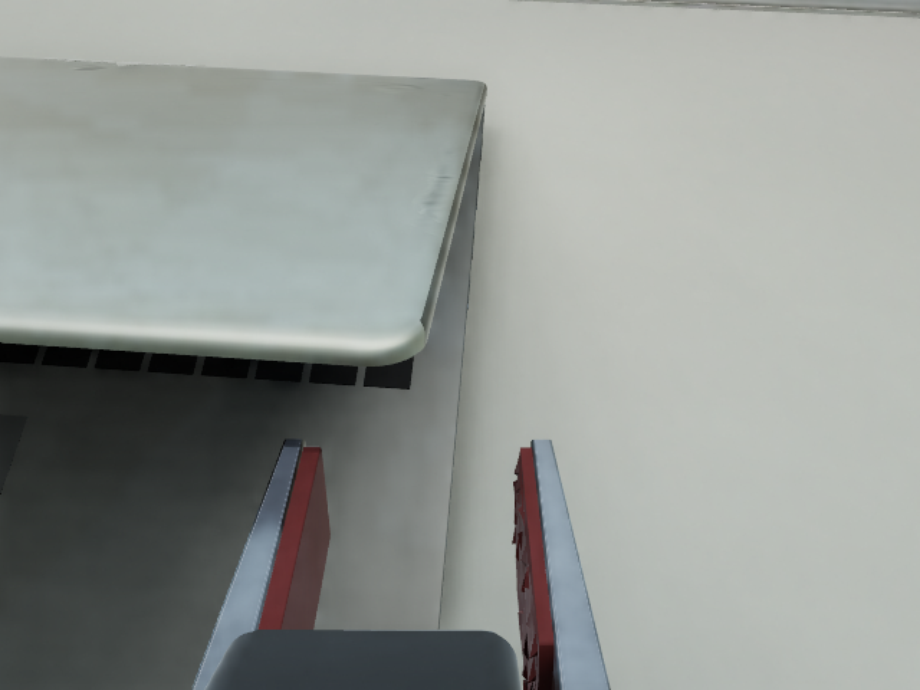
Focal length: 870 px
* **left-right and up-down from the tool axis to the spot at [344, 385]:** left 3cm, down 6cm
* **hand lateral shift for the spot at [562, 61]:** right 5cm
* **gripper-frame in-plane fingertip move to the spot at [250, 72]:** left 8cm, up 2cm
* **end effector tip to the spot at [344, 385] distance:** 14cm
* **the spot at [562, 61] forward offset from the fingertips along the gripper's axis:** 28cm
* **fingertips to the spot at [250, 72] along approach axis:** 23cm
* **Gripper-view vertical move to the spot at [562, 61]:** up
